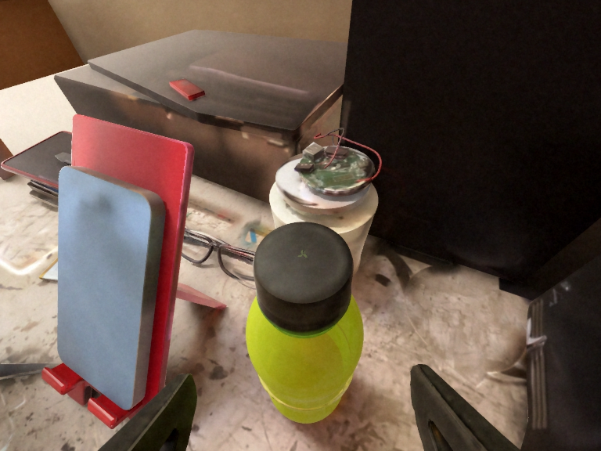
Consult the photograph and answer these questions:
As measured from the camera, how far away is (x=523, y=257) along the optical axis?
0.757ft

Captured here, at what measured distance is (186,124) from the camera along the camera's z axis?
1.039 ft

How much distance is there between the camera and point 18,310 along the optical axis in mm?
248

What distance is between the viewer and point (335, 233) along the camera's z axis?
0.083 metres

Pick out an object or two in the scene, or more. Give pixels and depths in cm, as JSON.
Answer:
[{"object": "blue-grey phone", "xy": [106, 281], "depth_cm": 14.3}, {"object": "red phone stand", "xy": [128, 160], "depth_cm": 13.7}, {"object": "green circuit board", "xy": [338, 179], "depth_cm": 19.3}, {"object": "red-edged phone", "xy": [34, 165], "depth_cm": 32.5}, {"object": "white disc", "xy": [317, 206], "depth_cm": 18.7}]

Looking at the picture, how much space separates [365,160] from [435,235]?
0.383ft

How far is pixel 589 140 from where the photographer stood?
0.518 ft

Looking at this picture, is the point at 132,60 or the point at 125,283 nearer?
the point at 125,283

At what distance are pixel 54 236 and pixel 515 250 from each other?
51.0 cm

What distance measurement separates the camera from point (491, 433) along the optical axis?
0.060 meters

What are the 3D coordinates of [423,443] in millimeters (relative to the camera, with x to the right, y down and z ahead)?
(40, 71, 82)

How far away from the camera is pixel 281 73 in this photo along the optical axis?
0.351m

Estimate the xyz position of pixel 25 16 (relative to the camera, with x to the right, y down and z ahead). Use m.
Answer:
(-0.950, -0.720, 0.867)

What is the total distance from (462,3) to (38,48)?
1405 mm

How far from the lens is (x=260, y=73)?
353 mm

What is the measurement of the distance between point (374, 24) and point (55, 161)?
40.7 centimetres

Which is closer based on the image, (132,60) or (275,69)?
(275,69)

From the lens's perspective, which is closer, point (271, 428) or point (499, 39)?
point (499, 39)
